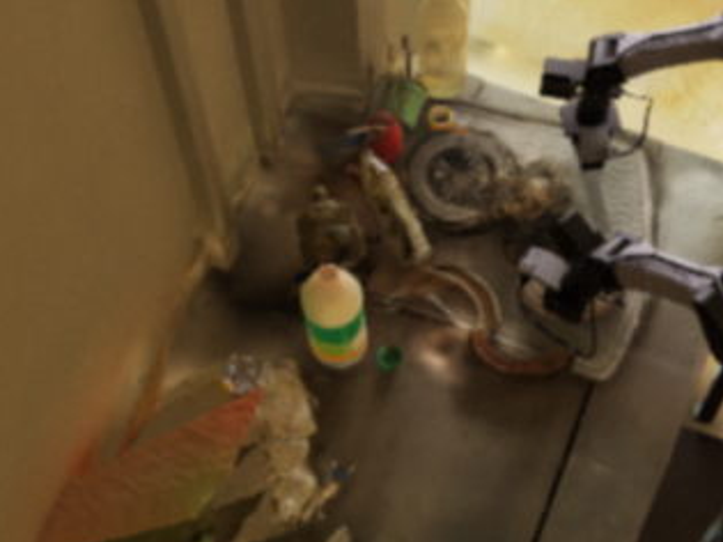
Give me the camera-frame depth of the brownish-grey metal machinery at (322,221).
1.98 metres.
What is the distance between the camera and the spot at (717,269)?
1.57 metres.
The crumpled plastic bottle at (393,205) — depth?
2.04 metres.
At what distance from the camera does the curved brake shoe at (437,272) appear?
2.03 metres.
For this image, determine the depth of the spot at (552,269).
1.88 metres.
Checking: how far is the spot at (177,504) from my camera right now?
1.71 metres.
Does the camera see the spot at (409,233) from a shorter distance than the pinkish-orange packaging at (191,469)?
No.
